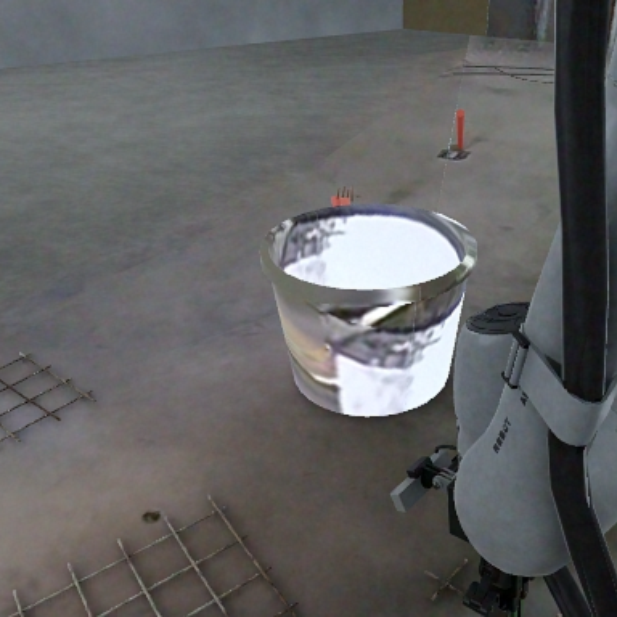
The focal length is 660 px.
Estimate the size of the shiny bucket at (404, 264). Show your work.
Real span ≈ 25.7 cm
Edge pixels: (278, 310), (461, 310)
Apparent span = 461 - 278 = 183 px
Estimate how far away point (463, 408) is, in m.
0.530
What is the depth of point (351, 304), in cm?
83.3
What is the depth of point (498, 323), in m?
0.499
